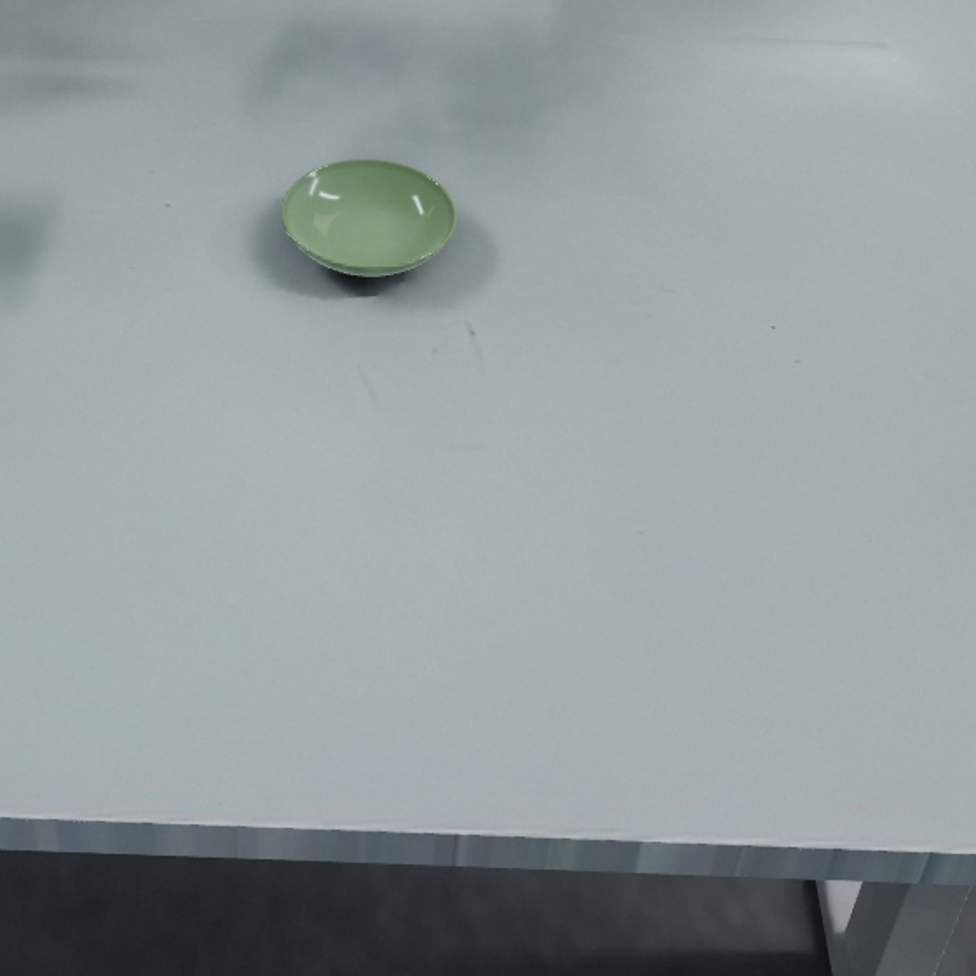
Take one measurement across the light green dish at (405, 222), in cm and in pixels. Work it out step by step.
True size ≈ 10.1 cm
Edges: (280, 217), (456, 217)
Size in the image = 456 − 280 = 176 px
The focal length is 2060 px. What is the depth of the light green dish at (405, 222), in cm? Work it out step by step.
Distance = focal length × true size ÷ size in the image = 2060 × 10.1 ÷ 176 = 118.2 cm
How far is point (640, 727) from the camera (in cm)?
95.5
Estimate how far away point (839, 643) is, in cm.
100.0
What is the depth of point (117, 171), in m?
1.226
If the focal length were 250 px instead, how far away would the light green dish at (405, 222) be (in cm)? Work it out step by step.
Distance = focal length × true size ÷ size in the image = 250 × 10.1 ÷ 176 = 14.3 cm
